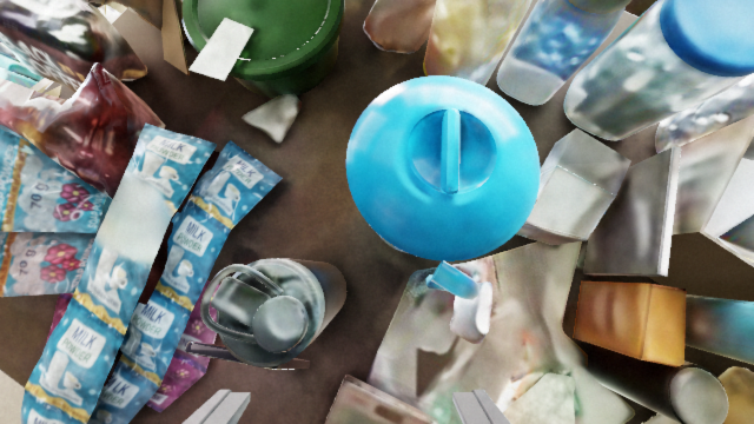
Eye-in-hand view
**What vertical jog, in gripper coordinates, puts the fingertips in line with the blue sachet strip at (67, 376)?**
Down 8.2 cm

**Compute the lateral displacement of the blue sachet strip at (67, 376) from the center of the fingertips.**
Left 31.1 cm

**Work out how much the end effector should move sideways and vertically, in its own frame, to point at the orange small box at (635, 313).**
Right 26.2 cm / down 1.2 cm

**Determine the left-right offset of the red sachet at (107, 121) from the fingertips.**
Left 27.8 cm

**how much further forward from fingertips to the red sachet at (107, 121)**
About 17.5 cm

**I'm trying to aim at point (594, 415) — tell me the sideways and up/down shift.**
Right 26.3 cm / down 14.6 cm

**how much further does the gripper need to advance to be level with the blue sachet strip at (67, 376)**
About 18.0 cm

